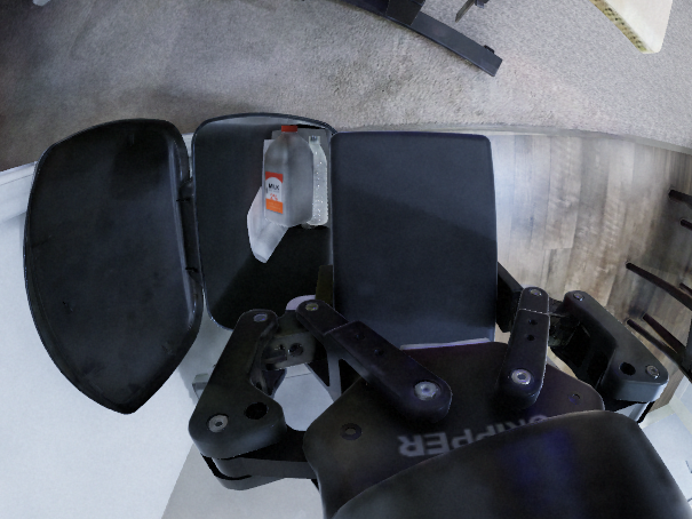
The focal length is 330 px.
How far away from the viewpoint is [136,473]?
42.0cm

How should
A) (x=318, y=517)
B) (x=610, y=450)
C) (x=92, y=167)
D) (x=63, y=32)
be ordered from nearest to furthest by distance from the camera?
(x=610, y=450) < (x=92, y=167) < (x=318, y=517) < (x=63, y=32)

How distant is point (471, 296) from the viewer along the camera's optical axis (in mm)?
135

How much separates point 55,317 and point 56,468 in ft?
0.76

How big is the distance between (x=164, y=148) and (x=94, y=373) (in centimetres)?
34.4

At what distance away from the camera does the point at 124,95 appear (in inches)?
36.28

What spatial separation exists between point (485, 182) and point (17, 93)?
198.9 centimetres

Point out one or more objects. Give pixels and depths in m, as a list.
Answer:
- milk jug (283, 210): 0.773 m

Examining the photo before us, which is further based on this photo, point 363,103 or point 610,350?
point 363,103

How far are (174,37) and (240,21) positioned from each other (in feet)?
0.83

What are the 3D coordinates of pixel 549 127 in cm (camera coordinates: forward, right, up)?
(93.4, 71.9, 46.9)

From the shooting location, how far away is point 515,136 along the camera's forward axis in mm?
962

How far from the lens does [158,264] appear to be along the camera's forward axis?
1.570ft

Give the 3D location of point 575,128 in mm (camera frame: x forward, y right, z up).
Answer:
(924, 842, 483)

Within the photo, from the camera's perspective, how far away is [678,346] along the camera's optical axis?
3.098ft

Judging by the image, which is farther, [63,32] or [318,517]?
[63,32]

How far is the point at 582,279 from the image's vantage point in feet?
3.82

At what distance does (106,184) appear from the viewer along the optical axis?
1.114 ft
